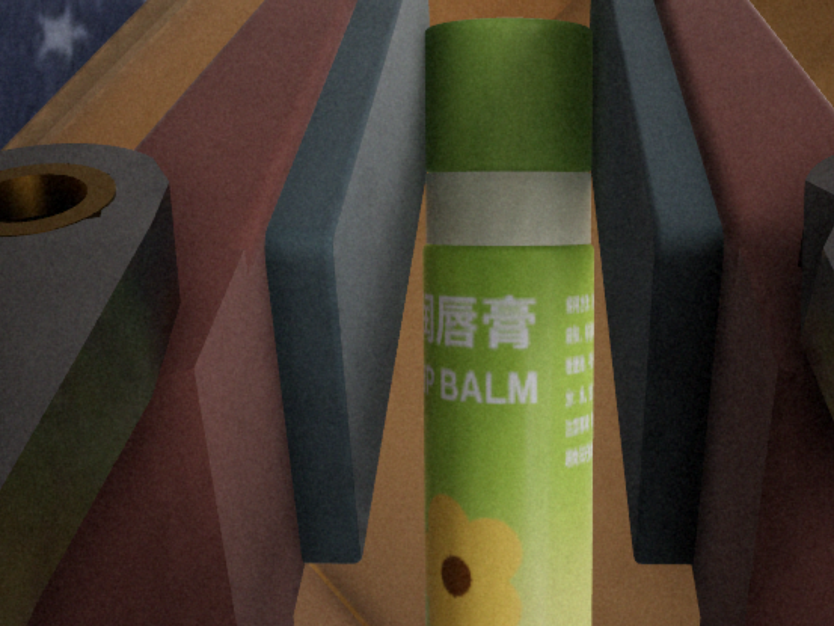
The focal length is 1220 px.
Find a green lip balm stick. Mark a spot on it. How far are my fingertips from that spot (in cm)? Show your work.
Where the fingertips would meet: at (509, 38), depth ≈ 10.7 cm
Green lip balm stick: at (515, 151), depth ≈ 9.9 cm
Forward = object depth − fingertip depth = 9.9 − 10.7 = -0.8 cm
Right of the fingertips ≈ 0.0 cm
Down from the fingertips ≈ 1.1 cm
Total distance = √(forward² + right² + down²) = √((-0.8)² + 0.0² + 1.1²) = 1.4 cm
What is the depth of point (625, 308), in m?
0.069
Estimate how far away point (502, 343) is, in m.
0.100
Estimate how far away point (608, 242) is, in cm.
8.3
